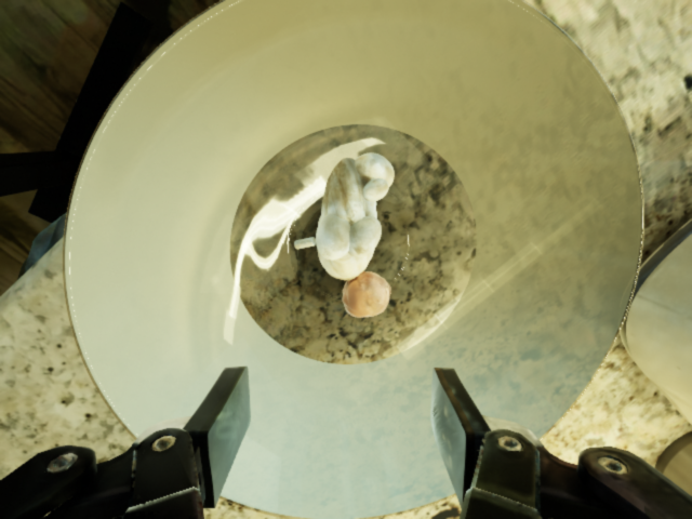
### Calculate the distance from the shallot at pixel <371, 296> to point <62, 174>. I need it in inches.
40.2 in.

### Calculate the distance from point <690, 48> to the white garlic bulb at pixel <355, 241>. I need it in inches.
11.4 in.

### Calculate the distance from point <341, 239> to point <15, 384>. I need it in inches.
10.9 in.

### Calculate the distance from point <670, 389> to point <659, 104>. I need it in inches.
9.0 in.

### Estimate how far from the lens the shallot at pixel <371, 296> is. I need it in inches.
9.8 in.

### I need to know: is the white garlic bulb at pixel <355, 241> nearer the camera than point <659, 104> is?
Yes.

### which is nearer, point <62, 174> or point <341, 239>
Point <341, 239>.

